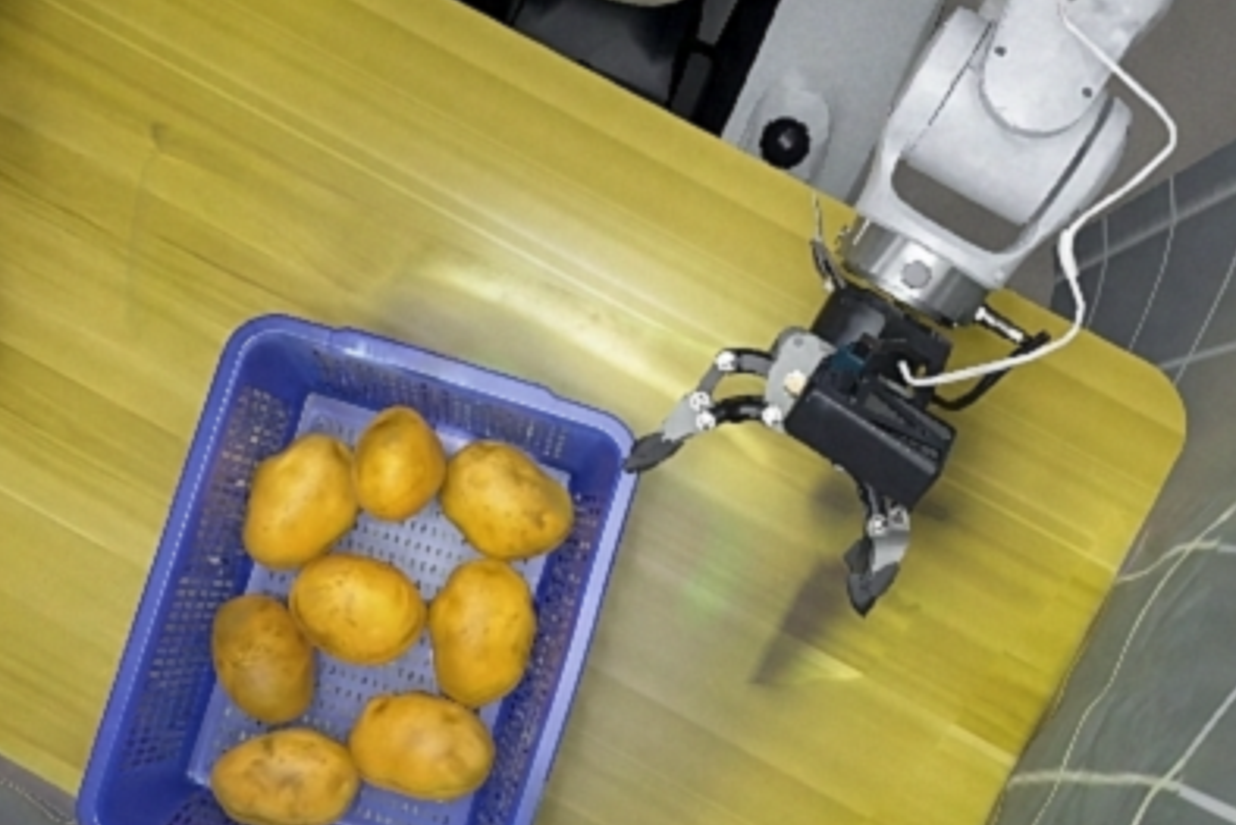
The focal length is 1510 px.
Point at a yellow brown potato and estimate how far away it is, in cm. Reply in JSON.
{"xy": [265, 641], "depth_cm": 93.4}
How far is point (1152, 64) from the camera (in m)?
1.78
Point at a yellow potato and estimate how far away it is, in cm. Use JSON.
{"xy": [368, 600], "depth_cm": 94.0}
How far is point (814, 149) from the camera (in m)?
1.40
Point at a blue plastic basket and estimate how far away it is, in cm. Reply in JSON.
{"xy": [271, 356], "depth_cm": 94.5}
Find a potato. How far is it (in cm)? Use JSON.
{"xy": [315, 516], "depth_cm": 95.2}
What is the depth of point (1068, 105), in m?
0.68
